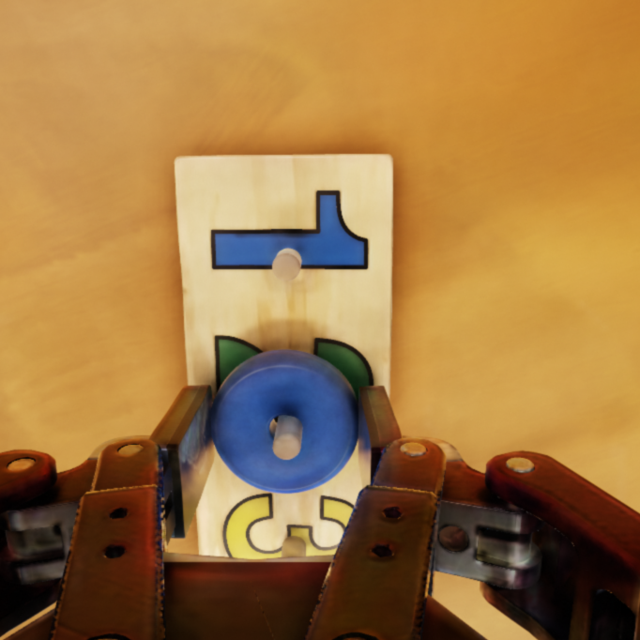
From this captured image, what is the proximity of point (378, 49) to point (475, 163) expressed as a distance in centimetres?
3.8

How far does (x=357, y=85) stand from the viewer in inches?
6.19

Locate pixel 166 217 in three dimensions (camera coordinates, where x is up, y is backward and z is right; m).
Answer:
(0.027, -0.165, -0.041)

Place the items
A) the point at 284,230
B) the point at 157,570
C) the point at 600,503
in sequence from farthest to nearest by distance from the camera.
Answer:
the point at 284,230, the point at 600,503, the point at 157,570

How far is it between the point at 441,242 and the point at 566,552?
87 millimetres

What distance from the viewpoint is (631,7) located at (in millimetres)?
153

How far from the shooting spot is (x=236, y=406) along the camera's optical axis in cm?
15.4

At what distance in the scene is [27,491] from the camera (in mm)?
105

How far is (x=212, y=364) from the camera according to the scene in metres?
0.162

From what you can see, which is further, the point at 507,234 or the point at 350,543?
the point at 507,234

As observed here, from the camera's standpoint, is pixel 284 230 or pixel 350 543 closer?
pixel 350 543

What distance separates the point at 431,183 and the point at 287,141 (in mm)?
39

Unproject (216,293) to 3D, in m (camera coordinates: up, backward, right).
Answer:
(0.007, -0.157, -0.027)

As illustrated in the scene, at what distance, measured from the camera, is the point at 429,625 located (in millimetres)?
74

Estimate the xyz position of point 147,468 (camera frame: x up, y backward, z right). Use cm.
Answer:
(-2.6, -10.8, -3.0)

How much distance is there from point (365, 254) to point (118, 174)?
6.8cm

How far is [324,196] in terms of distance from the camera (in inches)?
5.97

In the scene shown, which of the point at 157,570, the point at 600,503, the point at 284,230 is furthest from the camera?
the point at 284,230

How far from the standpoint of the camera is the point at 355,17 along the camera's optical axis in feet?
0.503

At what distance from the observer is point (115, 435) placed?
0.180 m

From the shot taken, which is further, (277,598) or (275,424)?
(275,424)

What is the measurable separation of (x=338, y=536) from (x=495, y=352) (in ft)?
0.225
